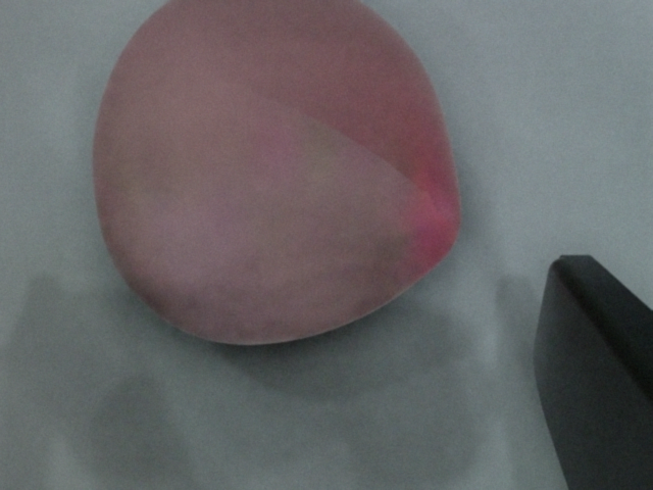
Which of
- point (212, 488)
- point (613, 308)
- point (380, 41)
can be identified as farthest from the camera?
point (212, 488)

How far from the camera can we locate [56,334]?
0.508ft

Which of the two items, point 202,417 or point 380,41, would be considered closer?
point 380,41

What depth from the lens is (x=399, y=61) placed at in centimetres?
12.0

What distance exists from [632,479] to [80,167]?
0.403 feet

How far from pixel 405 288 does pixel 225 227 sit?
0.124ft

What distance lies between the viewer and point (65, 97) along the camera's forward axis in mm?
164

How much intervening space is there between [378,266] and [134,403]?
62mm

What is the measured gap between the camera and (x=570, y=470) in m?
0.10

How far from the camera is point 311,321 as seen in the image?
0.13 meters

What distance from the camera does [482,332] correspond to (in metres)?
0.15

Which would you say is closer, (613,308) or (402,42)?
(613,308)

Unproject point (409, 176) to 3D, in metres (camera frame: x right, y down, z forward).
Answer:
(0.013, -0.011, 0.119)

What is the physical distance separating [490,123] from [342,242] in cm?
6.3

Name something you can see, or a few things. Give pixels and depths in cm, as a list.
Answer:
- round pinkish-red toy (212, 112): 10.7 cm

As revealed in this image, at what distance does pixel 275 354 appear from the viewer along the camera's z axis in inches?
6.07

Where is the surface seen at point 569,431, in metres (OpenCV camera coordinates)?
(0.034, 0.026, 0.105)

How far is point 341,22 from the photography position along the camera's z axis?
11.6cm
